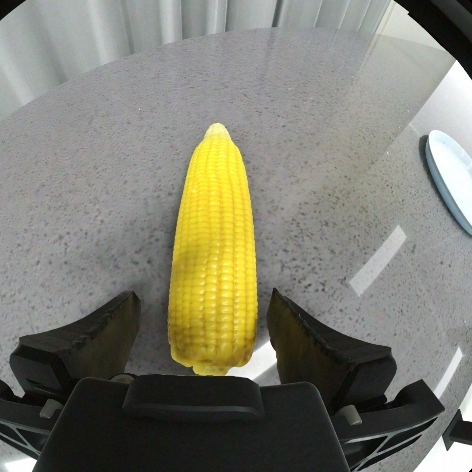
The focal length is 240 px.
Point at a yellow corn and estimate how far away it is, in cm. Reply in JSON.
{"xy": [223, 282], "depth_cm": 10.7}
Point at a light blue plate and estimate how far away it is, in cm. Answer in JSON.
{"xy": [454, 189], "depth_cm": 19.4}
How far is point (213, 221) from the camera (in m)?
0.120
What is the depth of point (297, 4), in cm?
31.5
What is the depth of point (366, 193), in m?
0.183
